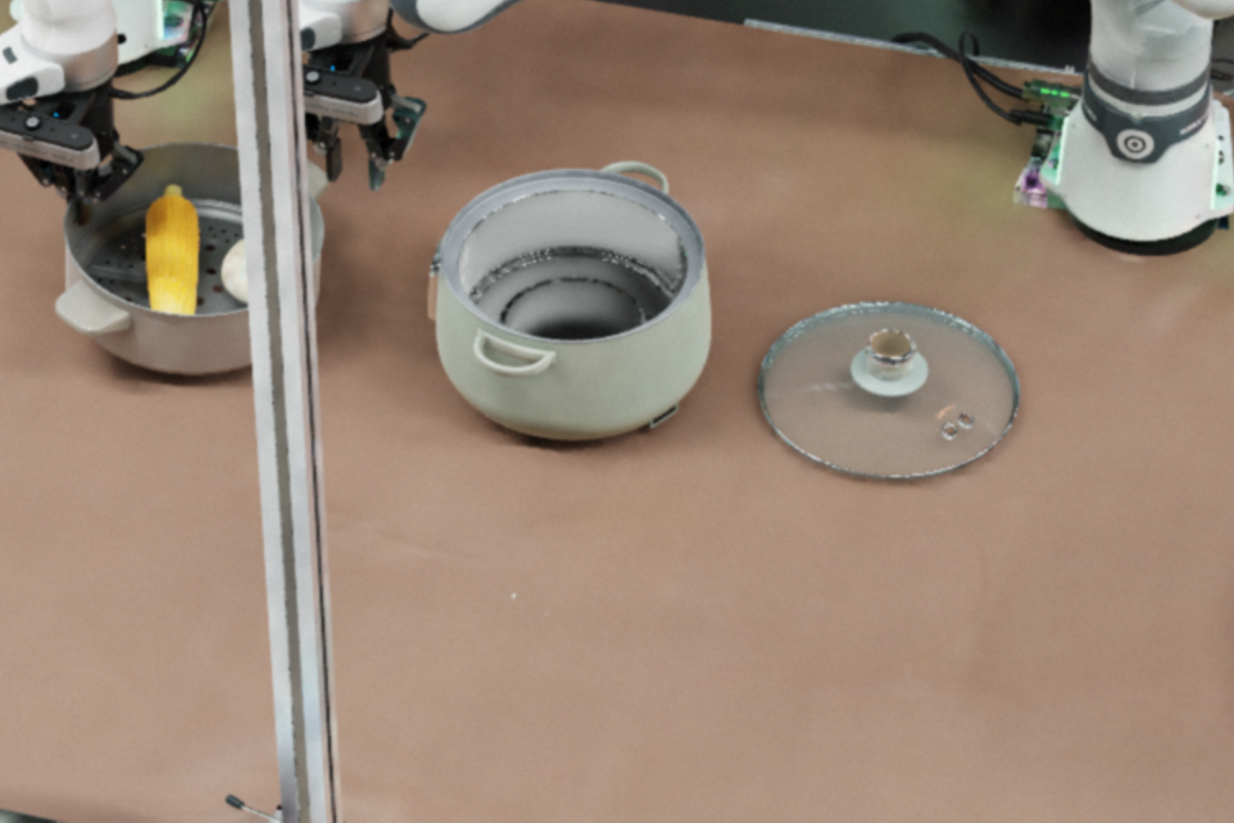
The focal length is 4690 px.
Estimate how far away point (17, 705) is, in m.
4.043
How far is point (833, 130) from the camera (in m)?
4.613
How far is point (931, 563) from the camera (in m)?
4.136
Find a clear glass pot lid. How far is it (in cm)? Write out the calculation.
Location: (867, 374)
Edges: (759, 391), (1018, 391)
Apparent span = 1018 − 759 = 259 px
Real span ≈ 23.7 cm
Distance from the camera = focal length × real span / apparent span = 4690 × 23.7 / 259 = 429.2 cm
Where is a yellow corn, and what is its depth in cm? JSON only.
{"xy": [172, 209], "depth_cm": 444.1}
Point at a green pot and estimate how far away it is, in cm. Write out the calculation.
Location: (548, 312)
Edges: (436, 321), (709, 287)
Apparent span = √((709 − 436)² + (321 − 287)²) = 275 px
Real span ≈ 25.0 cm
Distance from the camera = focal length × real span / apparent span = 4690 × 25.0 / 275 = 426.4 cm
